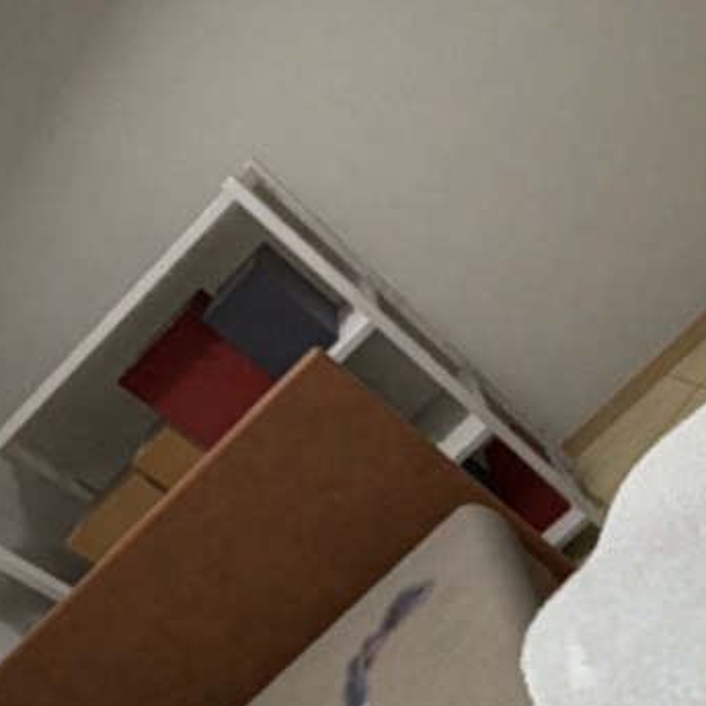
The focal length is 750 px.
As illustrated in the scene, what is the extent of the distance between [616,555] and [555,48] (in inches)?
64.16

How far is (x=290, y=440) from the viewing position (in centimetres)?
155.9

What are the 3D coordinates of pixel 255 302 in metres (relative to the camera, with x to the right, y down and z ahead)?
(-0.199, -0.108, 1.744)

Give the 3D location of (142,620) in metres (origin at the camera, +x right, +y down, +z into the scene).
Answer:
(-0.431, 0.576, 1.690)

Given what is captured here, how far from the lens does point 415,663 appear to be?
4.298ft

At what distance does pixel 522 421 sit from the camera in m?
2.215

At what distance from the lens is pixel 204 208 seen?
2.049 meters

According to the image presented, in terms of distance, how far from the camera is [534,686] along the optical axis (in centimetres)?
62.9

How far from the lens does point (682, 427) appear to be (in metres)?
0.698

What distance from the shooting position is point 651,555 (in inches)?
24.38

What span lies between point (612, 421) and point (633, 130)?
0.880 metres

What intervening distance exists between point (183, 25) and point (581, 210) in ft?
3.602

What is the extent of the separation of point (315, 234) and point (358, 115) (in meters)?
0.327

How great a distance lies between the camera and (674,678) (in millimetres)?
543

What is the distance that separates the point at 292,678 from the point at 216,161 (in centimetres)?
125.6

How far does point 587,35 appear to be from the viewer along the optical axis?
6.256ft

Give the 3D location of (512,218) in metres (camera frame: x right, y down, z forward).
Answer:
(0.454, -0.374, 2.060)

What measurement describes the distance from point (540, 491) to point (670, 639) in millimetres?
1401
